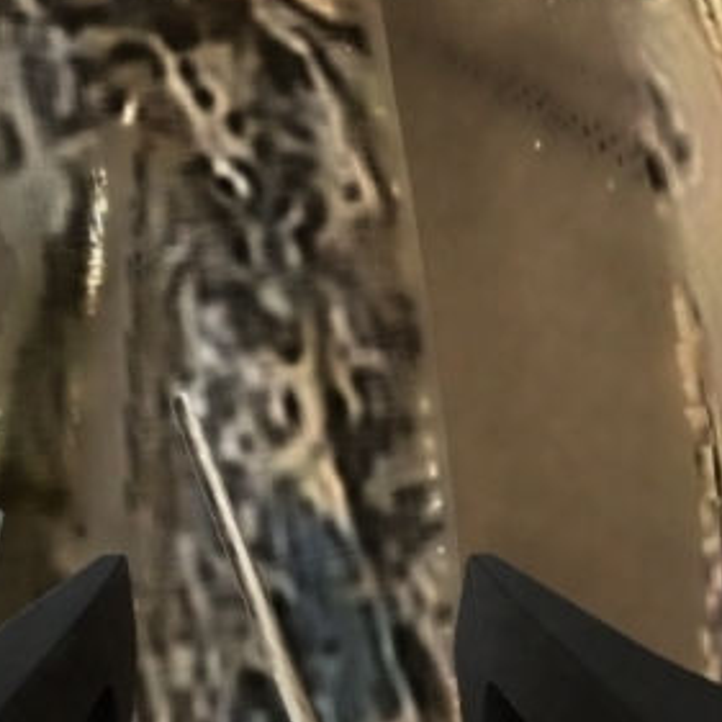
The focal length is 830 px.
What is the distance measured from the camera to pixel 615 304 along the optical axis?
0.109m

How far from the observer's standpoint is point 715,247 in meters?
0.100

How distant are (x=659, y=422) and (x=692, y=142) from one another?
37 mm

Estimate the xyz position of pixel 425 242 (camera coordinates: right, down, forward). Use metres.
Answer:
(0.013, -0.023, 0.163)

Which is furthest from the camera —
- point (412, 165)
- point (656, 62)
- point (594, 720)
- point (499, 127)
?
point (412, 165)

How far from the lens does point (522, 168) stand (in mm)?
128

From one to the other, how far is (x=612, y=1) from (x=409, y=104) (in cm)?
6.6

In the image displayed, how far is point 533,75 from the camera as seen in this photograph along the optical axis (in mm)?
122

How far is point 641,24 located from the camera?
102 millimetres

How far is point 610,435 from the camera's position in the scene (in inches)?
4.40

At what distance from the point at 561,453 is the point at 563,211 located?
3.6 centimetres

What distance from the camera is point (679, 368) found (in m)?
0.098

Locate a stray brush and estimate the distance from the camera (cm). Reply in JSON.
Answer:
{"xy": [281, 648], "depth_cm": 13.9}

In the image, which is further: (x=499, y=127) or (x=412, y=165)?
(x=412, y=165)

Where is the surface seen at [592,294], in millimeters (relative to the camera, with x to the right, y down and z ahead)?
(32, -10, 114)

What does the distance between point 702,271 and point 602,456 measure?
3.0 centimetres

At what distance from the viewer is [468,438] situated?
0.499 ft
